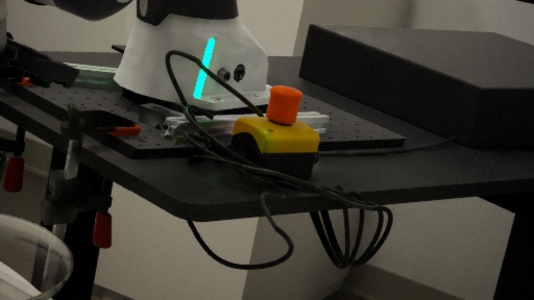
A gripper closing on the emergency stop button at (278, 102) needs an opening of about 0.03 meters.
